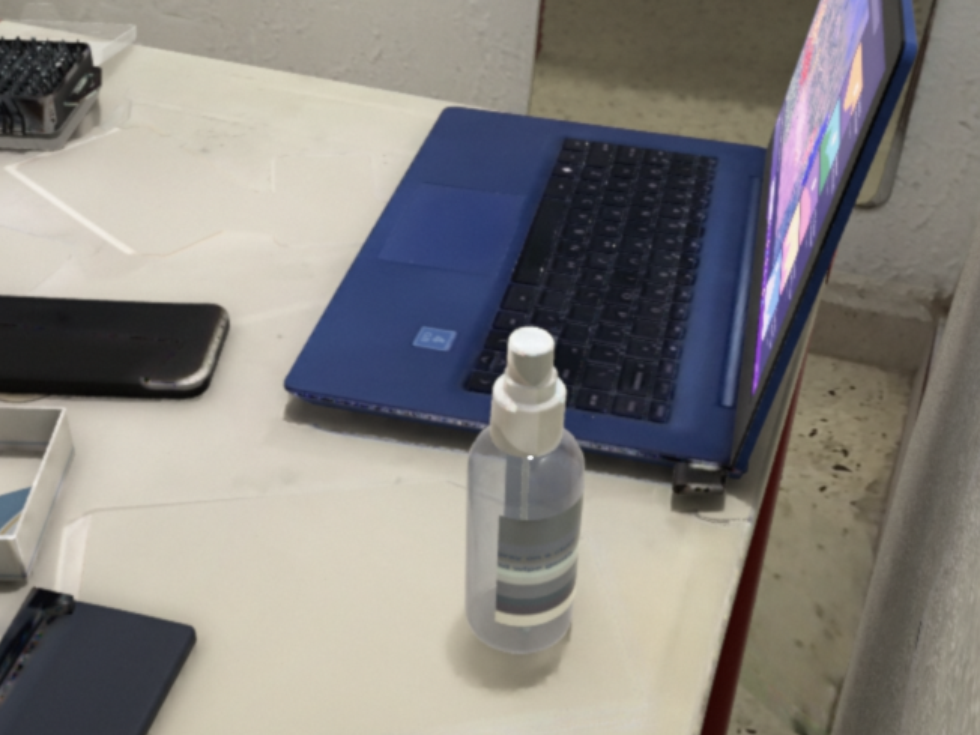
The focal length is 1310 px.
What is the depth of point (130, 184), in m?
0.86
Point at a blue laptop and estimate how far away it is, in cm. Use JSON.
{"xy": [696, 346], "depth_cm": 69.5}
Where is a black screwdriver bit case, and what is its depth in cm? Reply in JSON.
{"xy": [27, 56], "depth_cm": 92.8}
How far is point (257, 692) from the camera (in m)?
0.53
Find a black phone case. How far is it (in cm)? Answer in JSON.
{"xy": [71, 329], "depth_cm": 70.4}
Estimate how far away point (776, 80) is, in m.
1.78
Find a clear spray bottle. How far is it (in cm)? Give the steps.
Location: (501, 607)
Opposite edges: (466, 539), (579, 540)
Apparent size = √((579 - 466)² + (540 - 539)²) = 113 px
True size ≈ 4.5 cm
Depth = focal length · true size / apparent size = 1310 · 4.5 / 113 = 52.2 cm
